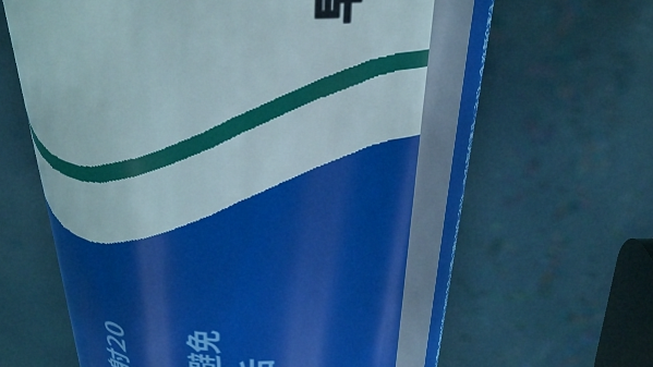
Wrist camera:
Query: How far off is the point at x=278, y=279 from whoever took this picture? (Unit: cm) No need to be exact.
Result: 8 cm
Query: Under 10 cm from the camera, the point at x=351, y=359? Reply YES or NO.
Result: YES
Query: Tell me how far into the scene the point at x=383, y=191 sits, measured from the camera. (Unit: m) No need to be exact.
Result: 0.07 m
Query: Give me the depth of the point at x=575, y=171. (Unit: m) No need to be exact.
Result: 0.11 m
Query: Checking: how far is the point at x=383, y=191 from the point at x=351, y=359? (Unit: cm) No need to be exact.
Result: 2 cm
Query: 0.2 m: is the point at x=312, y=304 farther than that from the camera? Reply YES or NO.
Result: NO
